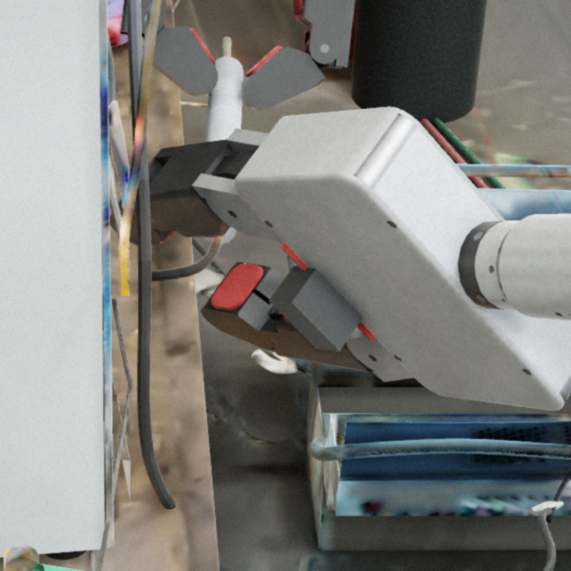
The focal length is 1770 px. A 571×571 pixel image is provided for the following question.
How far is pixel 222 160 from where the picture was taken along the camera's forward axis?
37.36 inches

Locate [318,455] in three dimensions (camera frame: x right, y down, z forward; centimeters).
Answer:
(3.2, 16.0, 167.6)

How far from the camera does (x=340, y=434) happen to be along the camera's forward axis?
1.781 meters

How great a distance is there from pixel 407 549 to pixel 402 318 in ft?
3.468

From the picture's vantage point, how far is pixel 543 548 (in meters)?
1.937

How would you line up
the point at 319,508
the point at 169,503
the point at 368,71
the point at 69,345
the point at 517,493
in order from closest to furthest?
the point at 69,345
the point at 169,503
the point at 517,493
the point at 319,508
the point at 368,71

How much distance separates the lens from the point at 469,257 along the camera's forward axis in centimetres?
82.9

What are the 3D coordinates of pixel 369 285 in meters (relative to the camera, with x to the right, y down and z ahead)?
(0.043, 0.000, 0.896)

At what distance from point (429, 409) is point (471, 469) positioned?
0.396 metres

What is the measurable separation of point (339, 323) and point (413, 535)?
1.024 meters

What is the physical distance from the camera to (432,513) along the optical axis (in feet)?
5.632

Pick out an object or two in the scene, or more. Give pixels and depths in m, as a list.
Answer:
- curved tube (179,274): 1.033 m
- dark grey cable (150,452): 0.959 m

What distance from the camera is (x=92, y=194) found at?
0.822 meters

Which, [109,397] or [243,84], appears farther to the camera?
[243,84]

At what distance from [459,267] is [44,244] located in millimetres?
195

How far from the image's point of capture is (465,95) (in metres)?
2.767

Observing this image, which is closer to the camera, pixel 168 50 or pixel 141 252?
pixel 141 252

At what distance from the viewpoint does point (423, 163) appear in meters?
0.824
